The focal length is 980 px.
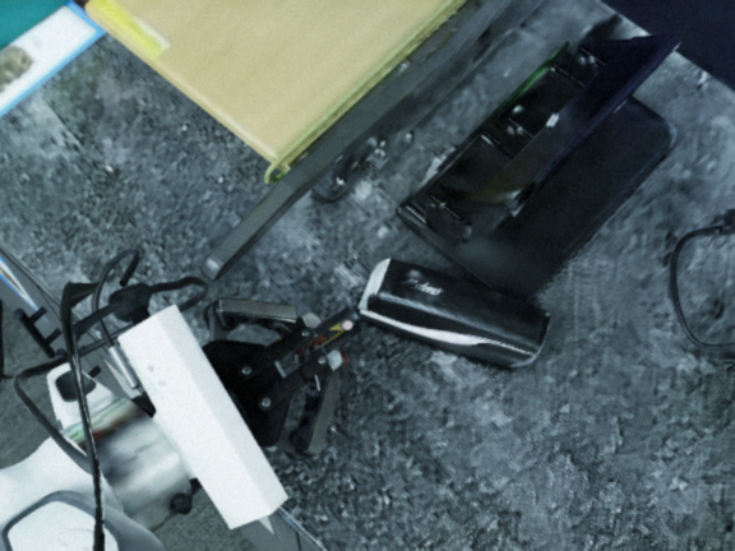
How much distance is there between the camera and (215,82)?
0.941 metres

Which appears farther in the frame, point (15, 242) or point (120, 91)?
point (120, 91)

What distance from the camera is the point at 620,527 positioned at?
83.1 centimetres

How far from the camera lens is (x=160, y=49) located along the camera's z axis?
3.135 feet

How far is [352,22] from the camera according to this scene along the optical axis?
38.40 inches

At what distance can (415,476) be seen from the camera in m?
0.843

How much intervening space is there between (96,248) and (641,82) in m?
0.517

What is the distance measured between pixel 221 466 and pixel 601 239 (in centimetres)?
50.5

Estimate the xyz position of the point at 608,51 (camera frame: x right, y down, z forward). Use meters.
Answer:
(0.226, -0.210, 0.929)

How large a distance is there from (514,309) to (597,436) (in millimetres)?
138

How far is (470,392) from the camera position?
2.873ft

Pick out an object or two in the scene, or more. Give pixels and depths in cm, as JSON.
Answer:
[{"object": "black hole punch", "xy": [581, 162], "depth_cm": 96.0}]

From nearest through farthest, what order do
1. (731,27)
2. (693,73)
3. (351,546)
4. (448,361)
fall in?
1. (351,546)
2. (448,361)
3. (731,27)
4. (693,73)

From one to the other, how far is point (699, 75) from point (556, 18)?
15.9cm

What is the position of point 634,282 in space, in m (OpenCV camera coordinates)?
(0.250, 0.007, 0.925)

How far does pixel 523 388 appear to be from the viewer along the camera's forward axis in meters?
0.879

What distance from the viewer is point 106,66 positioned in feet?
3.302
